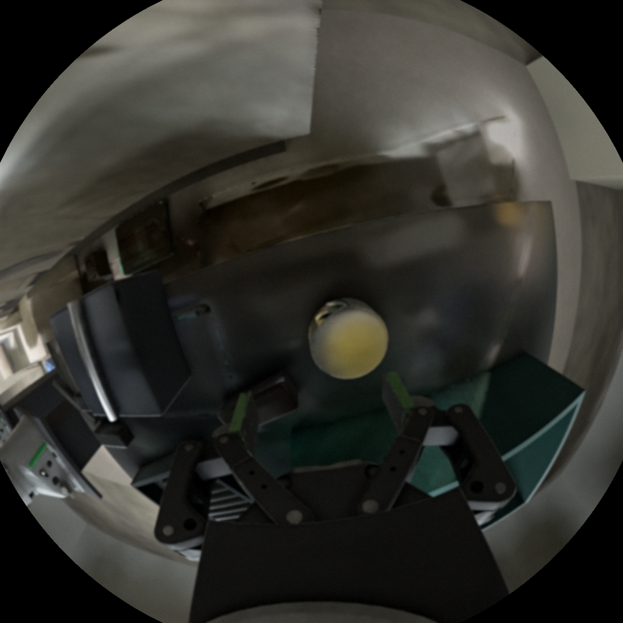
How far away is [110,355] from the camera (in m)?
0.143

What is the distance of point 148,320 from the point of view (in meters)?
0.168

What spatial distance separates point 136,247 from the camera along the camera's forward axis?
0.827 metres

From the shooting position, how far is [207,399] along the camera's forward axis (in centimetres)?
23.5

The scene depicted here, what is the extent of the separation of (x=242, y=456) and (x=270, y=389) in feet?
0.380

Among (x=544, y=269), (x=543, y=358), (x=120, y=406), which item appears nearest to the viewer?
(x=120, y=406)

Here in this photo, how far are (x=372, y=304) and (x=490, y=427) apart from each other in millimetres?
174

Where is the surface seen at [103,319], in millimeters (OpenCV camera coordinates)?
(-161, 6, 134)

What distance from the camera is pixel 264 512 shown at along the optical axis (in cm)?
6.5

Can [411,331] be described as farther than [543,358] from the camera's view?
No

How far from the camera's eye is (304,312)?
21.2 centimetres

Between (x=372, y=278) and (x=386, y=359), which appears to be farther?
(x=386, y=359)

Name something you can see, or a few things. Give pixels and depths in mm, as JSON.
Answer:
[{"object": "pale yellow disc", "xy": [337, 338], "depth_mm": 188}, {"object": "dark grey box", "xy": [131, 373], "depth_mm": 147}, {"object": "silver metal rod", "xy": [91, 357], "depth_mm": 134}]

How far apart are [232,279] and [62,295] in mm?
1285

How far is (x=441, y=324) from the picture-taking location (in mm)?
222

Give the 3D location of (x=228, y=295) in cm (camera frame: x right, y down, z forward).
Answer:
(-7.5, -1.5, 20.5)

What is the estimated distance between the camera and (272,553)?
0.024 m

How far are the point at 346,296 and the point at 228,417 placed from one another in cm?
16.6
